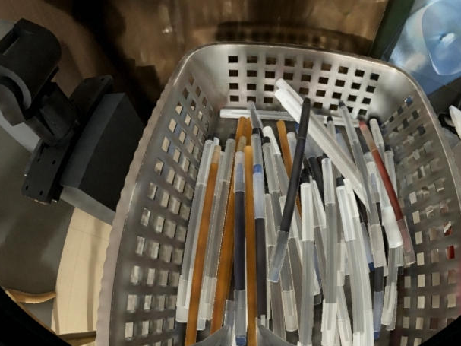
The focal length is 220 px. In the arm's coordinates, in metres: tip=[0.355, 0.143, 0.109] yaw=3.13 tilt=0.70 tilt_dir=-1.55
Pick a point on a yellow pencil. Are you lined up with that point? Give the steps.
Yellow pencil: at (198, 277)
Spot straight below the gripper: (245, 319)
Error right in the picture ≈ -0.031 m
Error up in the picture ≈ 0.029 m
Picture right, in the arm's axes = (cos(yaw), sin(yaw)) = (cos(3.13), sin(3.13)) = (-1.000, 0.012)
Picture up, in the arm's axes = (-sin(yaw), cos(yaw)) = (-0.012, -1.000)
Move = error right * picture right + error up * picture up = -0.031 * (-1.000, 0.012) + 0.029 * (-0.012, -1.000) = (0.031, -0.029) m
Target = tip + move = (0.355, 0.143) + (0.031, -0.029) = (0.386, 0.114) m
Length of the move = sqrt(0.031^2 + (-0.029)^2) = 0.042 m
Lined up (within 0.02 m)? 0.042 >= 0.02, so no
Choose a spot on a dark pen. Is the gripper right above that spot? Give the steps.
Dark pen: at (241, 211)
Spot straight below the gripper: (245, 319)
Error right in the picture ≈ -0.003 m
Error up in the picture ≈ 0.074 m
Picture right, in the arm's axes = (cos(yaw), sin(yaw)) = (cos(3.13), sin(3.13)) = (-1.000, 0.012)
Picture up, in the arm's axes = (-sin(yaw), cos(yaw)) = (-0.012, -1.000)
Move = error right * picture right + error up * picture up = -0.003 * (-1.000, 0.012) + 0.074 * (-0.012, -1.000) = (0.002, -0.074) m
Target = tip + move = (0.355, 0.143) + (0.002, -0.074) = (0.357, 0.069) m
Length of the move = sqrt(0.002^2 + (-0.074)^2) = 0.074 m
Lined up (within 0.02 m)? 0.074 >= 0.02, so no
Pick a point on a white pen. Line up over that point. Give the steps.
White pen: at (330, 312)
Spot straight below the gripper: (245, 319)
Error right in the picture ≈ 0.056 m
Error up in the picture ≈ 0.002 m
Picture right, in the arm's axes = (cos(yaw), sin(yaw)) = (cos(3.13), sin(3.13)) = (-1.000, 0.012)
Picture up, in the arm's axes = (-sin(yaw), cos(yaw)) = (-0.012, -1.000)
Move = error right * picture right + error up * picture up = 0.056 * (-1.000, 0.012) + 0.002 * (-0.012, -1.000) = (-0.056, -0.001) m
Target = tip + move = (0.355, 0.143) + (-0.056, -0.001) = (0.299, 0.142) m
Length of the move = sqrt((-0.056)^2 + (-0.001)^2) = 0.056 m
Lined up to begin with (within 0.02 m)? 0.056 >= 0.02, so no
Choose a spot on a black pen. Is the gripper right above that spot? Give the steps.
Black pen: at (284, 231)
Spot straight below the gripper: (245, 319)
Error right in the picture ≈ 0.025 m
Error up in the picture ≈ 0.058 m
Picture right, in the arm's axes = (cos(yaw), sin(yaw)) = (cos(3.13), sin(3.13)) = (-1.000, 0.012)
Picture up, in the arm's axes = (-sin(yaw), cos(yaw)) = (-0.012, -1.000)
Move = error right * picture right + error up * picture up = 0.025 * (-1.000, 0.012) + 0.058 * (-0.012, -1.000) = (-0.026, -0.058) m
Target = tip + move = (0.355, 0.143) + (-0.026, -0.058) = (0.329, 0.085) m
Length of the move = sqrt((-0.026)^2 + (-0.058)^2) = 0.064 m
Lined up (within 0.02 m)? 0.064 >= 0.02, so no
